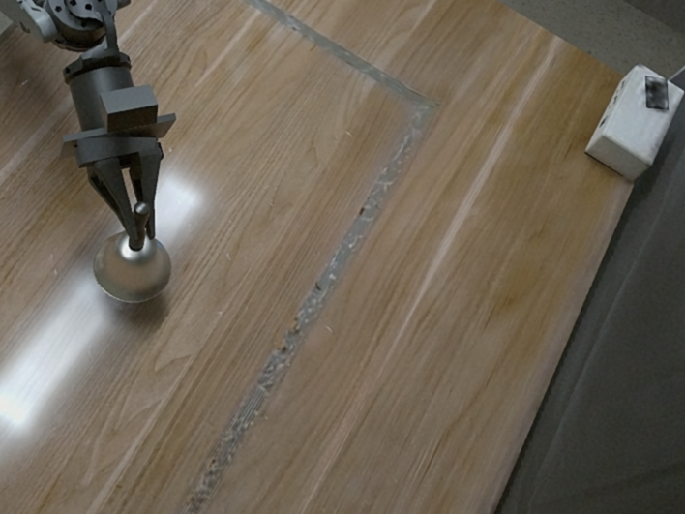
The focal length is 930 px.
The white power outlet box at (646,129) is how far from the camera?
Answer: 1.174 m
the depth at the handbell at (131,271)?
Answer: 0.876 m
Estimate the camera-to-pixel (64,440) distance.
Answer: 0.872 m
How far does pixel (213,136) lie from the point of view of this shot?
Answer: 1.061 m
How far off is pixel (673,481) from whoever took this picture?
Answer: 0.675 m
